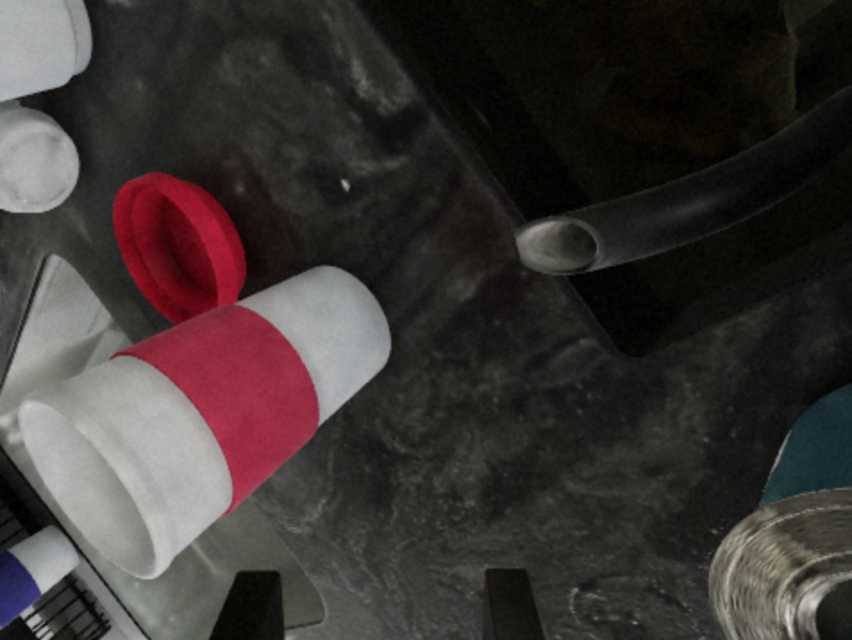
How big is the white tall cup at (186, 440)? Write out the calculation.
Real size: about 17.3 cm
Edges: (57, 501), (391, 344)
Size in pixels = sqrt((391 - 57)^2 + (501 - 344)^2) = 369 px
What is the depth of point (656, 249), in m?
0.12
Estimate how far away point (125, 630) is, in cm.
101.2
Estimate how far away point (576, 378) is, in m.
0.32
